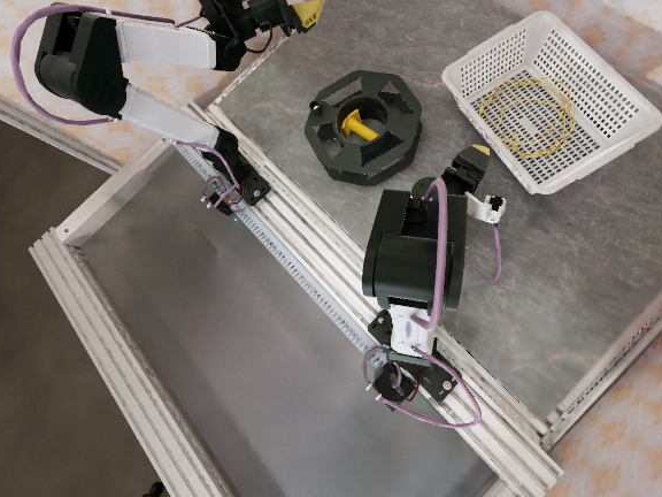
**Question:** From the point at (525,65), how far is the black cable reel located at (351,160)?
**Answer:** 19.1 inches

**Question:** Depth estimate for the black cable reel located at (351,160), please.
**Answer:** 27.6 inches

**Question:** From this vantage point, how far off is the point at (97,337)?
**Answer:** 34.4 inches

